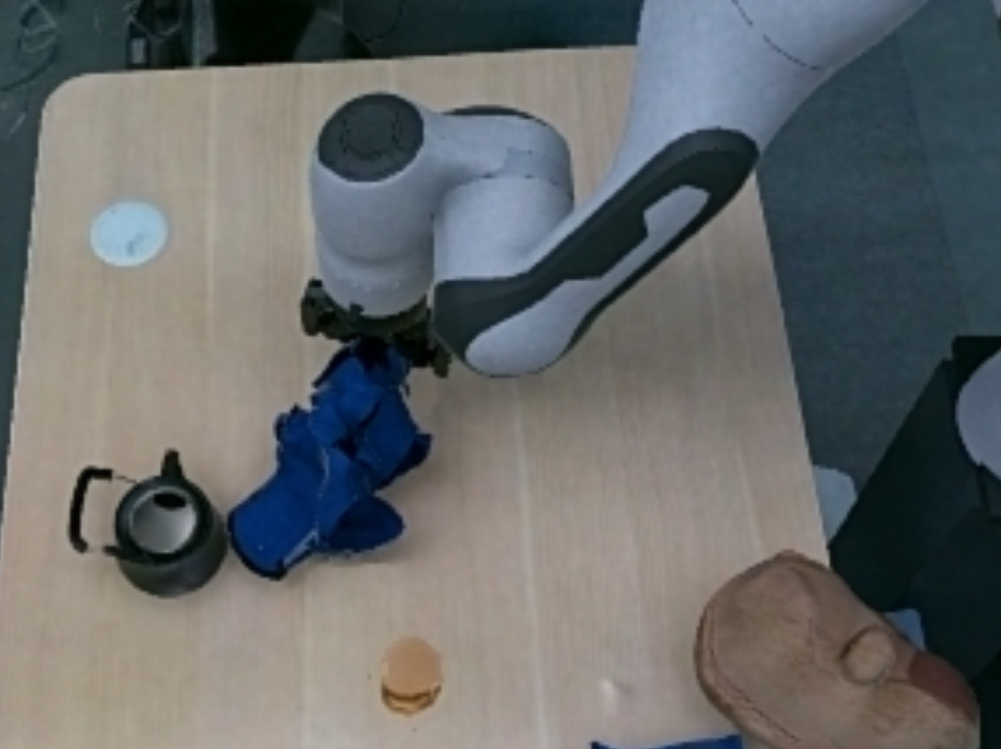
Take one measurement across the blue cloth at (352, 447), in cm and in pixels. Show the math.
Actual span ~ 19.7 cm
Opposite edges: (293, 566), (398, 355)
Span in the image = sqrt((398 - 293)**2 + (566 - 355)**2) = 236 px
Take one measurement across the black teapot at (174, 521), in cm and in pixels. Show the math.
Actual span ~ 9.1 cm
Opposite edges: (116, 563), (206, 499)
Span in the image = sqrt((206 - 116)**2 + (563 - 499)**2) = 110 px
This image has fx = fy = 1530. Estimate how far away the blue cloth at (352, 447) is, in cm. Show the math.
Depth = focal length * actual span / span in the image = 1530 * 19.7 / 236 = 127.7 cm
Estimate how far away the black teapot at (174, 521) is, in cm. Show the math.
Depth = focal length * actual span / span in the image = 1530 * 9.1 / 110 = 126.6 cm
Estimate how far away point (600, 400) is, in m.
1.339
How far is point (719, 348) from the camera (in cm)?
135.5
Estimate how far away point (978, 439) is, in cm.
126.5
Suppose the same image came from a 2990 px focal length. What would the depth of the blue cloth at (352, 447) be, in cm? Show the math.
Depth = focal length * actual span / span in the image = 2990 * 19.7 / 236 = 249.6 cm
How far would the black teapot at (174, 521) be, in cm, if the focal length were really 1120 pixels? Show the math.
Depth = focal length * actual span / span in the image = 1120 * 9.1 / 110 = 92.7 cm
